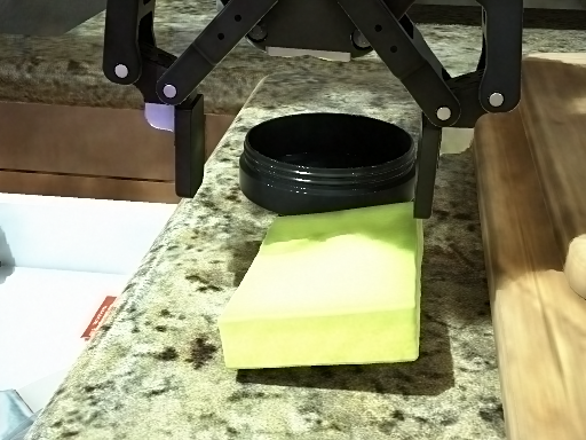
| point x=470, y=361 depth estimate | 32.6 cm |
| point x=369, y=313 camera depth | 29.0 cm |
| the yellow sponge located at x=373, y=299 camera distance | 29.6 cm |
